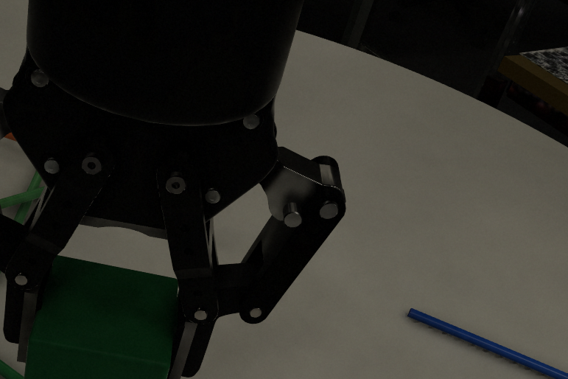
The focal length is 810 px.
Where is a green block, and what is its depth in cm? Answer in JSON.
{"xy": [79, 362], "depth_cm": 28.2}
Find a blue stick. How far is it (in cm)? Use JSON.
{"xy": [462, 333], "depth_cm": 63.2}
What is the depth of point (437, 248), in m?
0.733
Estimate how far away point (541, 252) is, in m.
0.767
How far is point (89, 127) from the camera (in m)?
0.242
